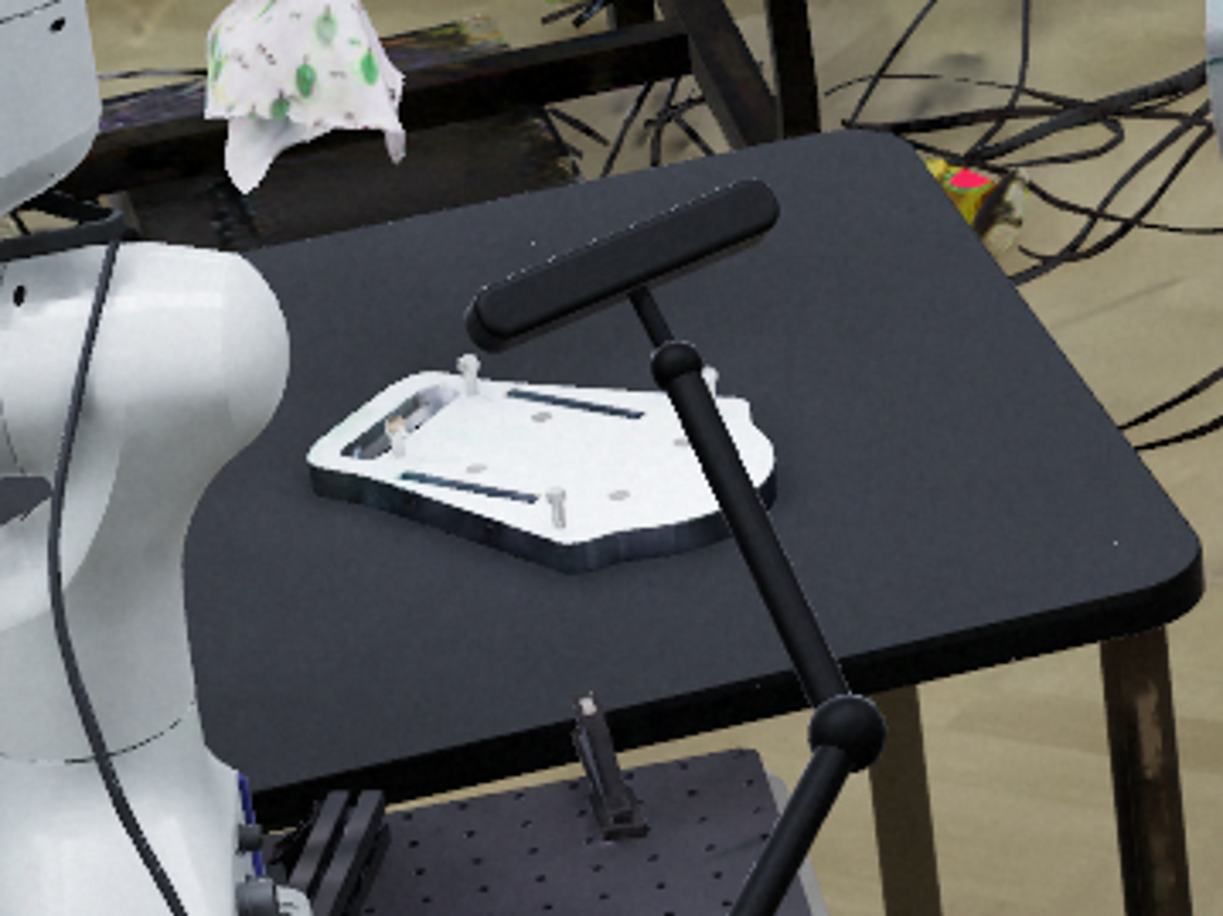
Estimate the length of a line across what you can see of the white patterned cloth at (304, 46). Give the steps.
Real span ≈ 9.9 cm
Endpoints: (207, 66), (374, 32)
Span in pixels = √((374 - 207)² + (66 - 32)²) = 170 px
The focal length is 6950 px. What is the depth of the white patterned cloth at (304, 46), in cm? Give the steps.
Depth = focal length · real span / span in pixels = 6950 · 9.9 / 170 = 404.7 cm
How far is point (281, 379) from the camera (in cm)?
337.6
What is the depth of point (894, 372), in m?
4.16
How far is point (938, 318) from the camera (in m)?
4.22
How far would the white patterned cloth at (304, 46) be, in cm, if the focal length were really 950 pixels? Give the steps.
Depth = focal length · real span / span in pixels = 950 · 9.9 / 170 = 55.3 cm
